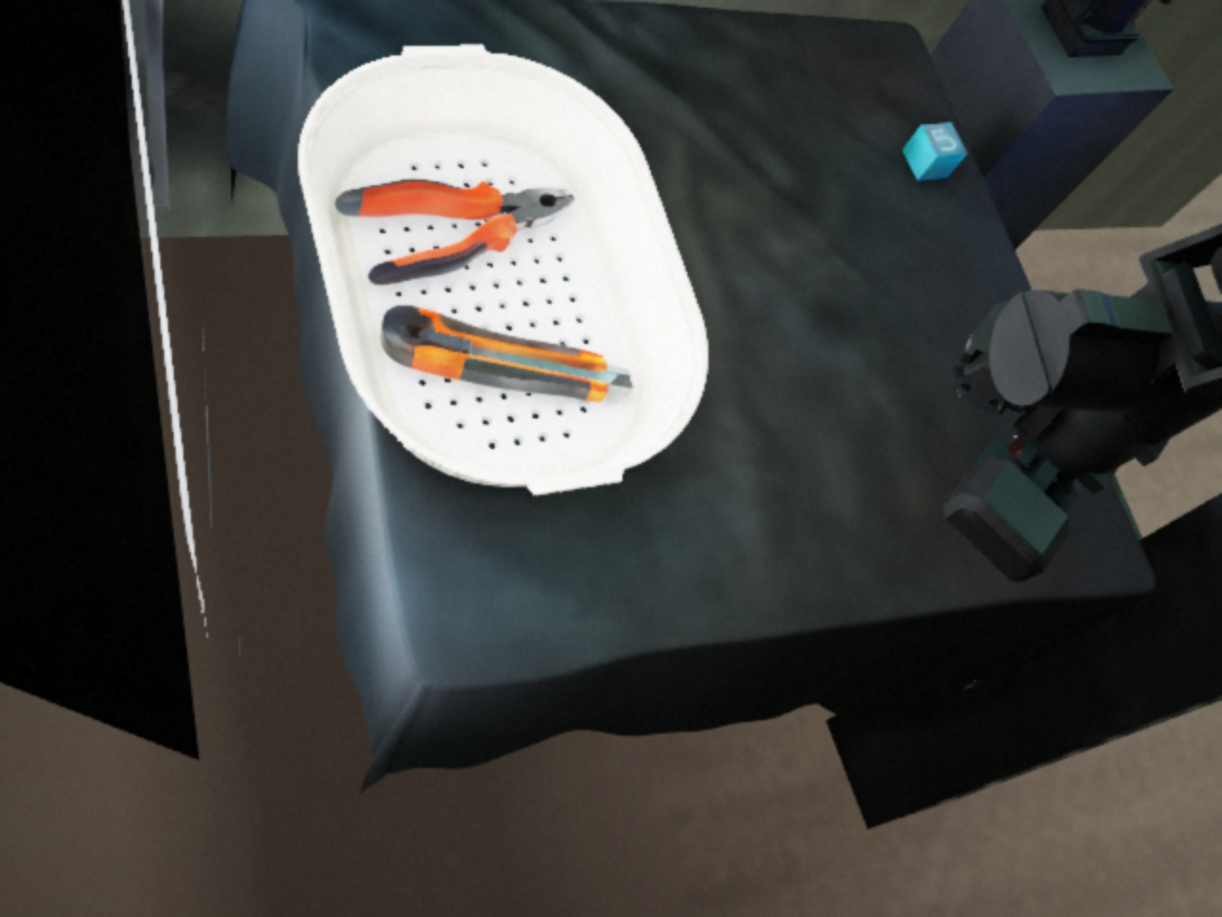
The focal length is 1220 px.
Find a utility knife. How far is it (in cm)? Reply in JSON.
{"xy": [493, 363], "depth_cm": 73.1}
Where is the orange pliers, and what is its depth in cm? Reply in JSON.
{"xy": [552, 205], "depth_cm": 80.9}
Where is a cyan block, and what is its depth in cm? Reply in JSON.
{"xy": [944, 155], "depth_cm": 92.1}
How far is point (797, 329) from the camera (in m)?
0.842
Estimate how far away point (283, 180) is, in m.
0.955
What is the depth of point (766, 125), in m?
0.921
